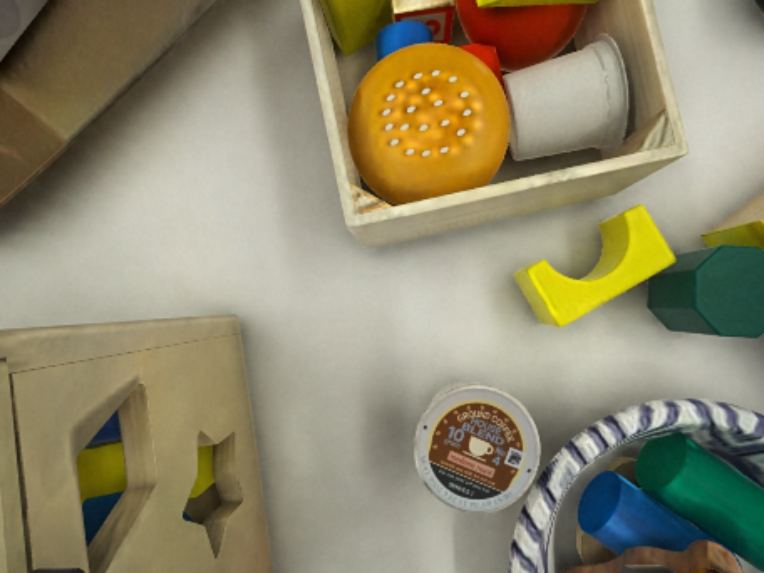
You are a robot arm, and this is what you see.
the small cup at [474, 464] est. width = 50 millimeters.
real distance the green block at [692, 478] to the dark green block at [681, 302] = 72 millimeters.
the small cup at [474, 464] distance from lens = 171 millimeters.
